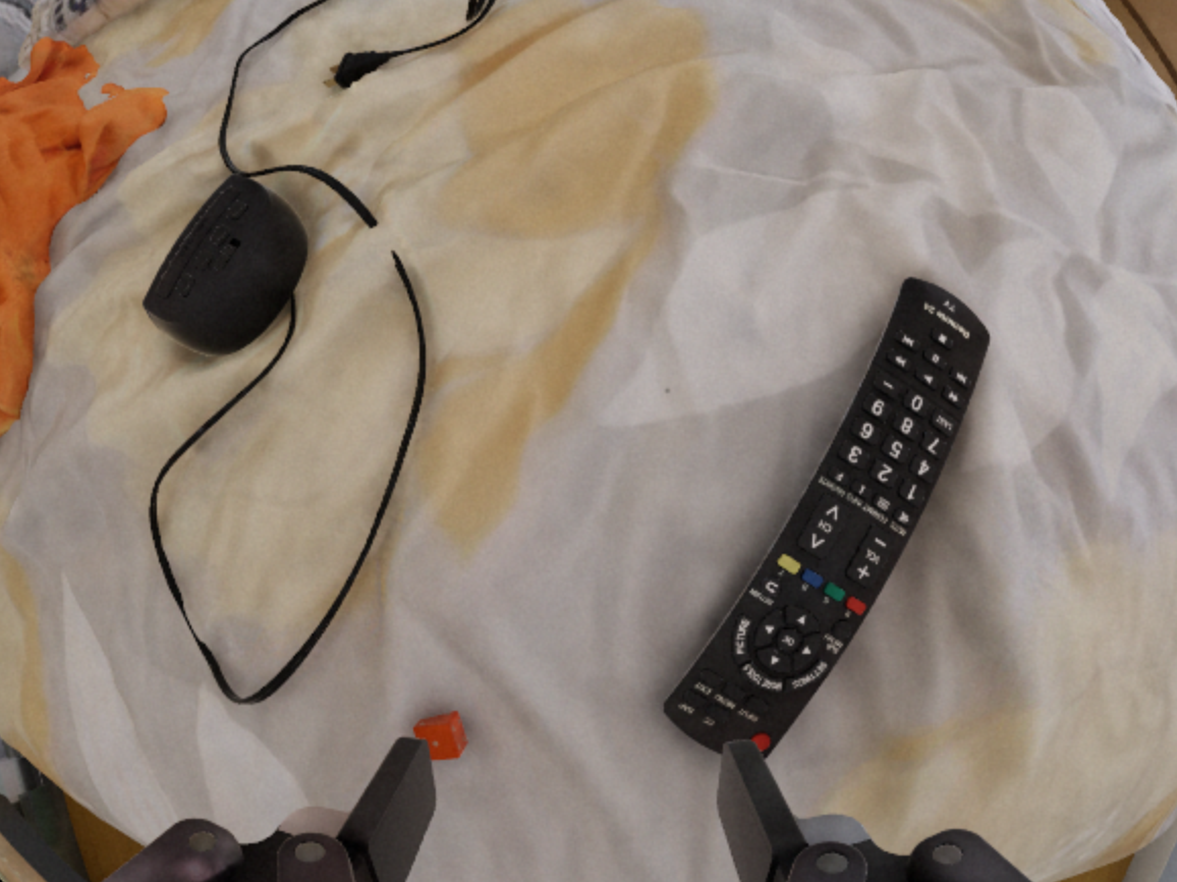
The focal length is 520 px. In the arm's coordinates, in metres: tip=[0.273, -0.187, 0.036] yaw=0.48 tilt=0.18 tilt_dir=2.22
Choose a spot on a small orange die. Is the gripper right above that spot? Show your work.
Small orange die: at (442, 738)
Spot straight below the gripper: (590, 658)
Offset right in the image ≈ -0.056 m
Offset up in the image ≈ -0.033 m
Image right, in the arm's axes = (cos(yaw), sin(yaw)) = (cos(0.48), sin(0.48)) = (0.887, 0.462)
Image up, in the arm's axes = (-sin(yaw), cos(yaw)) = (-0.462, 0.887)
Move = offset right * image right + offset up * image up = -0.056 * (0.887, 0.462) + (-0.033) * (-0.462, 0.887) = (-0.034, -0.055) m
Goal = tip + move = (0.273, -0.187) + (-0.034, -0.055) = (0.239, -0.242) m
Distance to move = sqrt((-0.034)^2 + (-0.055)^2) = 0.065 m
Lined up (within 0.02 m)? 0.065 >= 0.02, so no
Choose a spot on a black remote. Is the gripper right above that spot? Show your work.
Black remote: at (894, 471)
Spot straight below the gripper: (590, 658)
Offset right in the image ≈ 0.114 m
Offset up in the image ≈ 0.070 m
Image right, in the arm's axes = (cos(yaw), sin(yaw)) = (cos(0.48), sin(0.48)) = (0.887, 0.462)
Image up, in the arm's axes = (-sin(yaw), cos(yaw)) = (-0.462, 0.887)
Move = offset right * image right + offset up * image up = 0.114 * (0.887, 0.462) + 0.070 * (-0.462, 0.887) = (0.069, 0.115) m
Goal = tip + move = (0.273, -0.187) + (0.069, 0.115) = (0.342, -0.072) m
Distance to move = sqrt(0.069^2 + 0.115^2) = 0.134 m
Lined up (within 0.02 m)? 0.134 >= 0.02, so no
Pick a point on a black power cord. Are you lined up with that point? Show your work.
Black power cord: at (279, 681)
Spot straight below the gripper: (590, 658)
Offset right in the image ≈ -0.118 m
Offset up in the image ≈ -0.012 m
Image right, in the arm's axes = (cos(yaw), sin(yaw)) = (cos(0.48), sin(0.48)) = (0.887, 0.462)
Image up, in the arm's axes = (-sin(yaw), cos(yaw)) = (-0.462, 0.887)
Move = offset right * image right + offset up * image up = -0.118 * (0.887, 0.462) + (-0.012) * (-0.462, 0.887) = (-0.099, -0.065) m
Goal = tip + move = (0.273, -0.187) + (-0.099, -0.065) = (0.174, -0.252) m
Distance to move = sqrt((-0.099)^2 + (-0.065)^2) = 0.118 m
Lined up (within 0.02 m)? 0.118 >= 0.02, so no
